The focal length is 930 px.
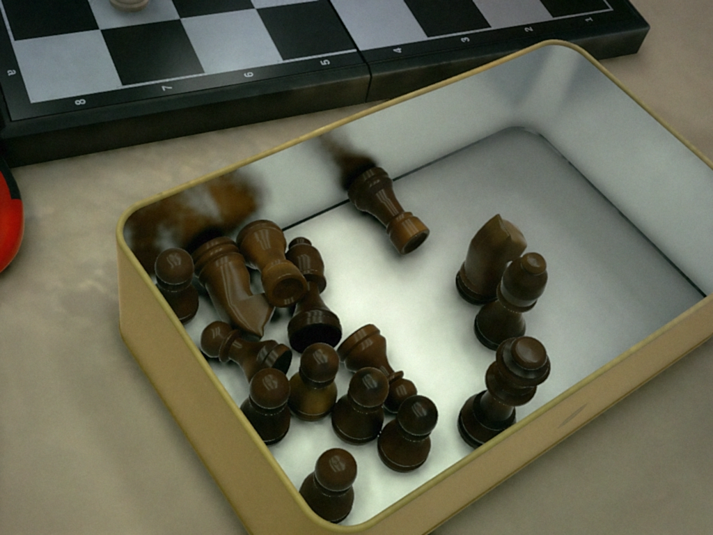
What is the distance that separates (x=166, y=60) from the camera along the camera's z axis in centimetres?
35.3

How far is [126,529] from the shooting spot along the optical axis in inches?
10.37

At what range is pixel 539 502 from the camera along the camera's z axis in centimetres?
29.0

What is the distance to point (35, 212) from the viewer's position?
1.059 feet

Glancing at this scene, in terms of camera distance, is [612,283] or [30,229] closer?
[30,229]

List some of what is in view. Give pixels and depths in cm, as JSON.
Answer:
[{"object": "brown chess queen", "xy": [531, 357], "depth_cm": 25.7}, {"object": "brown chess pawn", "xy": [411, 431], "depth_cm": 26.5}]

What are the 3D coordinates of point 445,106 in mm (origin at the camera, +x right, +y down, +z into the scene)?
(32, -58, 336)

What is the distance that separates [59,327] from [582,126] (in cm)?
20.7

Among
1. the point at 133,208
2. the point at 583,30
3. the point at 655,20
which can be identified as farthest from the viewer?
the point at 655,20

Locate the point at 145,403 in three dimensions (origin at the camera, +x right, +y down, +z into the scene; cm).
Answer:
(-6.5, 4.2, 28.7)

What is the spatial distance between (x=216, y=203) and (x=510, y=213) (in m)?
0.119

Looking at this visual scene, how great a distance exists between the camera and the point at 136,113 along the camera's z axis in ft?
1.103

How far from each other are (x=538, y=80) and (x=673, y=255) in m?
0.084

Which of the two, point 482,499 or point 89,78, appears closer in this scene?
point 482,499

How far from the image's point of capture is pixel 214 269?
0.977 ft

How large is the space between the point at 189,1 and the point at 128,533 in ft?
0.702

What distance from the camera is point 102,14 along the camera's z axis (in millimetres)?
362

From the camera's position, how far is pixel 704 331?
0.323 meters
